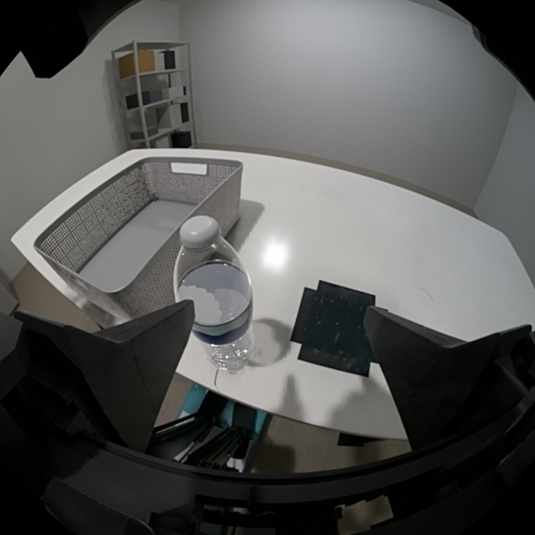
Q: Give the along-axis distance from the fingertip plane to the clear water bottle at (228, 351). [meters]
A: 0.080m
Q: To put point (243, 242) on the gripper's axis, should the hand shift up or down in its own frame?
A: down
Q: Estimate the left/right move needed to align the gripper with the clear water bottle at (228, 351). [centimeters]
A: left: 4.5cm
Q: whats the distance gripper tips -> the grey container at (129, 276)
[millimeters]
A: 364mm
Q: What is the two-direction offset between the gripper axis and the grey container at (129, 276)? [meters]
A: left: 0.260m, down: 0.069m
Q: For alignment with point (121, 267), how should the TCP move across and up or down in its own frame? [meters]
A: left: 0.289m, down: 0.057m
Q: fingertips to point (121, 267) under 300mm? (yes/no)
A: no
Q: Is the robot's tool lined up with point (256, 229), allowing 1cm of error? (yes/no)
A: no
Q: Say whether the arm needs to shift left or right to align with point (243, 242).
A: left
